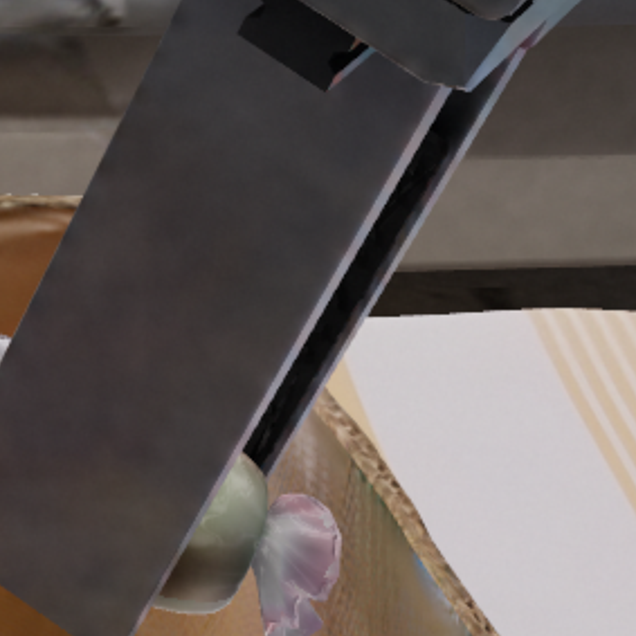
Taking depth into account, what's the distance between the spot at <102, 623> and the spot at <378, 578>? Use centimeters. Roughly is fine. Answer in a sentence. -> The spot at <102, 623> and the spot at <378, 578> sit about 23 cm from each other.
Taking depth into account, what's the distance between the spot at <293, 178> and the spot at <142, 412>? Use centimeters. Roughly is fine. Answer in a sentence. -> The spot at <293, 178> and the spot at <142, 412> sit about 3 cm from each other.
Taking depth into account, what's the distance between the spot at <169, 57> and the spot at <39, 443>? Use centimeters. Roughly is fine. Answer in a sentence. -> The spot at <169, 57> and the spot at <39, 443> sit about 4 cm from each other.
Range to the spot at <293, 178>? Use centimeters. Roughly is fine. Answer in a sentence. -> The z-distance from the camera to the spot at <293, 178> is 28 cm.
